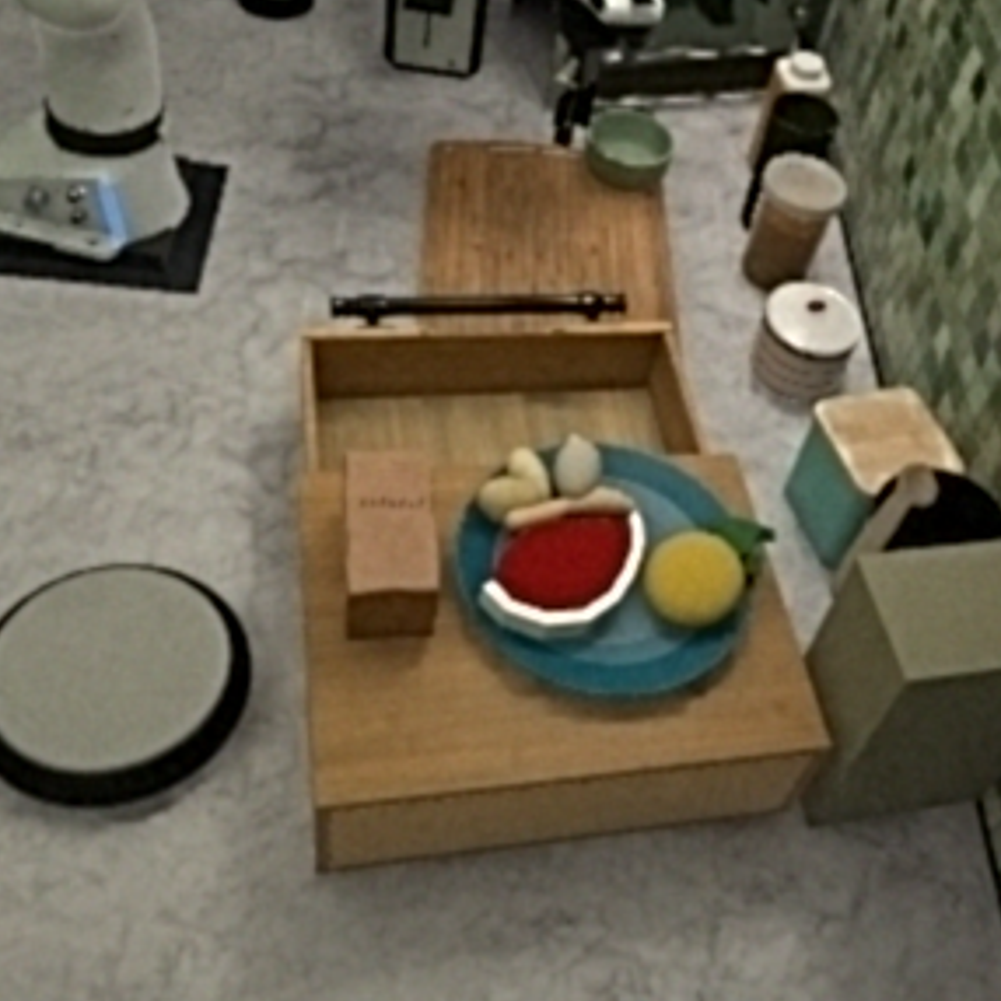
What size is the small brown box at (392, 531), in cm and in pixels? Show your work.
True size ≈ 14.8 cm
Endpoints: (392, 452), (392, 636)
Size in pixels = 636 − 452 = 184 px
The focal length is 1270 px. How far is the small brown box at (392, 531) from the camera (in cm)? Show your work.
Distance from the camera = focal length × true size ÷ size in pixels = 1270 × 14.8 ÷ 184 = 102.2 cm
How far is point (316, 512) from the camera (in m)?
1.078
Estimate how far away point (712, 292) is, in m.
1.547
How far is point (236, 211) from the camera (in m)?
1.485
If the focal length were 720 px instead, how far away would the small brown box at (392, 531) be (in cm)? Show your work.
Distance from the camera = focal length × true size ÷ size in pixels = 720 × 14.8 ÷ 184 = 57.9 cm
